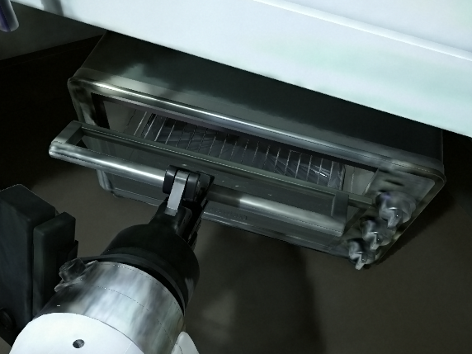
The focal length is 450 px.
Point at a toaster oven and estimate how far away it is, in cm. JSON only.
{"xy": [366, 198], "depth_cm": 46.5}
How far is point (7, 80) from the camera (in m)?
0.752
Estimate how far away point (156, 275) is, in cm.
29.2
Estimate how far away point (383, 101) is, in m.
0.285
